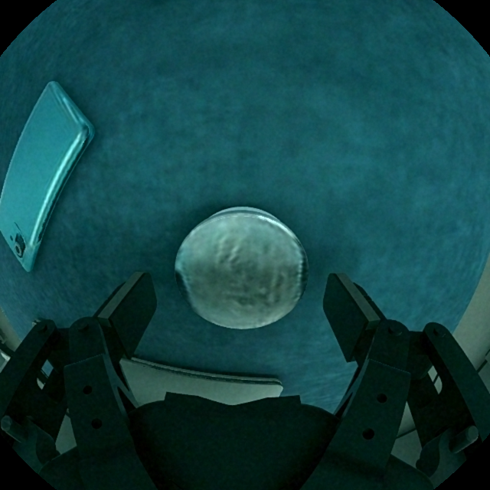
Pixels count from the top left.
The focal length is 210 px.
Which way and how far, horizontally and vertically, to line the fingers up with the light blue smartphone at (21, 207)?
Answer: left: 18.6 cm, up: 4.6 cm
Which way and how far, horizontally and vertically, to line the fingers up with the point at (298, 371)?
Answer: right: 5.6 cm, down: 12.5 cm
Which way and how far, horizontally and vertically, to line the fingers up with the point at (441, 233)?
Answer: right: 16.5 cm, up: 2.0 cm
Which way and how far, horizontally and vertically, to line the fingers up with the point at (215, 158)?
Answer: left: 1.3 cm, up: 6.0 cm
